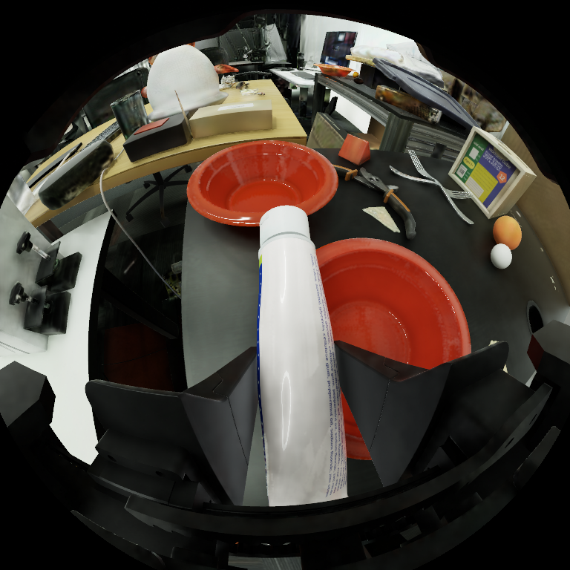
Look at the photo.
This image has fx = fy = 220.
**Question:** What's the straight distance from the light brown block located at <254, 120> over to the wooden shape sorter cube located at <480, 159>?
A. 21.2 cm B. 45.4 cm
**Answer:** B

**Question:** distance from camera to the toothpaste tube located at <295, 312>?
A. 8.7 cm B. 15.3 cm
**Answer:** A

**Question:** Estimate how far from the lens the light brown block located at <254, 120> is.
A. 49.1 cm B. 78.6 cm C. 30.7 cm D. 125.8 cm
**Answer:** C

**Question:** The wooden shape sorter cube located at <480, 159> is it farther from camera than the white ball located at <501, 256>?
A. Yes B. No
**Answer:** A

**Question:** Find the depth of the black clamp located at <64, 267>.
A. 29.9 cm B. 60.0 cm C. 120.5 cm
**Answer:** A

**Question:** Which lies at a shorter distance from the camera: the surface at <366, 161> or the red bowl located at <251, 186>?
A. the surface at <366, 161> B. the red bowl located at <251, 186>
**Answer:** B

